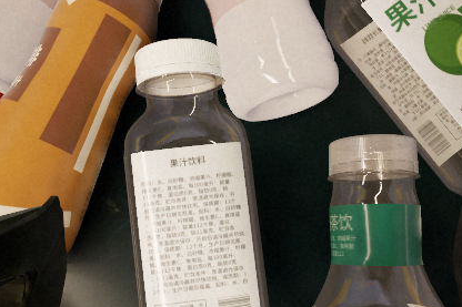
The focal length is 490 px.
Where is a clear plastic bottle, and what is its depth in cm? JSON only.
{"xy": [204, 154], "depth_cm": 19.9}
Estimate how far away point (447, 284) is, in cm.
25.5
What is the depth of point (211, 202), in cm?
19.8
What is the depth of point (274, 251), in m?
0.253
